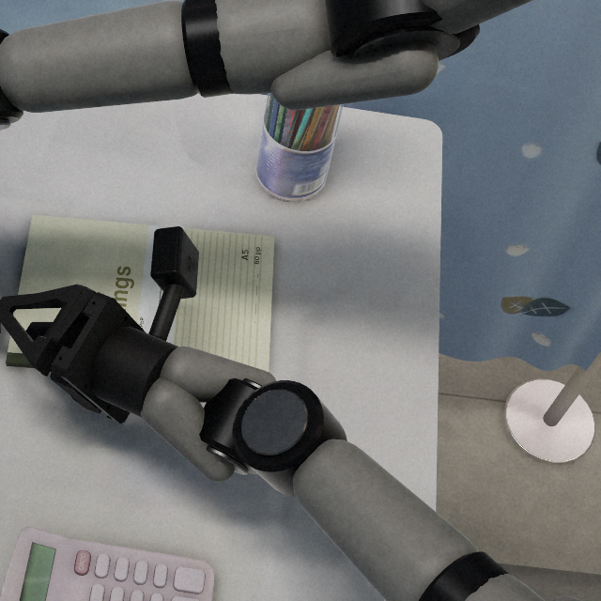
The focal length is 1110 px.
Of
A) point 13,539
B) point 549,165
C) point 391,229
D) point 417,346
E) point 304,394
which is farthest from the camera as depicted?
point 549,165

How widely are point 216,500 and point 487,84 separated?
500 millimetres

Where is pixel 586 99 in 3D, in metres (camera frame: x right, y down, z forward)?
(0.279, -0.197, 1.082)

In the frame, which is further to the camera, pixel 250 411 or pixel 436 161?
pixel 436 161

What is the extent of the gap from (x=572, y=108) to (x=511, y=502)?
0.78 meters

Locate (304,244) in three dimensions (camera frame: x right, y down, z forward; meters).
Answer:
(0.004, -0.050, 0.992)

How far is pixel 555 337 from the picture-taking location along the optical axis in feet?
4.82

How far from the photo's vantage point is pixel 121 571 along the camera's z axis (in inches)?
31.35

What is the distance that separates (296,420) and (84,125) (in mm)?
446

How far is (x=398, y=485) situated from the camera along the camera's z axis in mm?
689

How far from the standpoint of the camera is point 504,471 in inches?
67.65

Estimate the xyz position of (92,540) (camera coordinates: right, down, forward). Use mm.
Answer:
(-155, 179, 829)

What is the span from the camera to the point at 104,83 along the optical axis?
27.11 inches

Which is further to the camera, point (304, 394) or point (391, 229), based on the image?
point (391, 229)

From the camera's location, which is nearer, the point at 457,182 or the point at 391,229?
the point at 391,229

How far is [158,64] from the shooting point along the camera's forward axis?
679mm

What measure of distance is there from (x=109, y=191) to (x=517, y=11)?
40.3cm

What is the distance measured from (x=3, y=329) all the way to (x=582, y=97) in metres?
0.59

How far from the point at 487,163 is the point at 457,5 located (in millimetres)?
597

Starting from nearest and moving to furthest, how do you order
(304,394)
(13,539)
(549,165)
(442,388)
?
(304,394)
(13,539)
(549,165)
(442,388)

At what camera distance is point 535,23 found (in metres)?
1.01

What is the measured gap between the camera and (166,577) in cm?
80.5

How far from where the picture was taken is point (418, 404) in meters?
0.92
